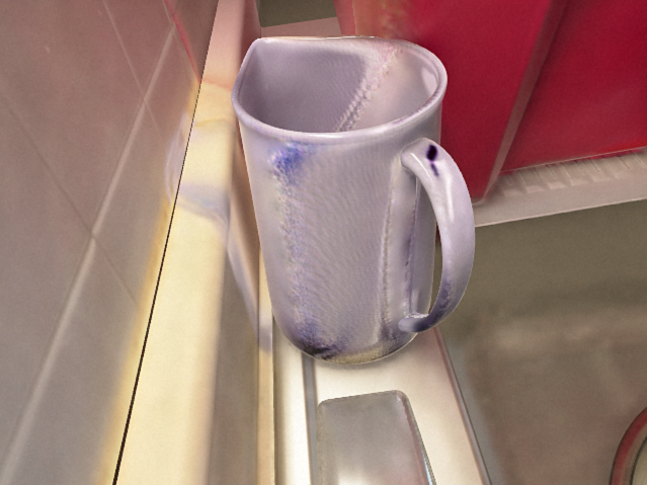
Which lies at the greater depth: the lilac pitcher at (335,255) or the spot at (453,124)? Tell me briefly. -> The more distant is the spot at (453,124).
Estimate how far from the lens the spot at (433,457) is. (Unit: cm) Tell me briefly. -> Somewhere near 24.3 centimeters.
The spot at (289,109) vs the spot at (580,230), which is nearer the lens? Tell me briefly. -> That's the spot at (289,109).
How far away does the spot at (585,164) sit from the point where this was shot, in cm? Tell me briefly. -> Depth: 37.5 centimeters.
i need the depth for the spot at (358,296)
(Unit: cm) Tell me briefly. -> It's roughly 23.6 centimeters from the lens.
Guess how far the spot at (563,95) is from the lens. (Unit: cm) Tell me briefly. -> It's 30.5 centimeters away.
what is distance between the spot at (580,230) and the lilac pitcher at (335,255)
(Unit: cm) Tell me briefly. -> 28.6 centimeters
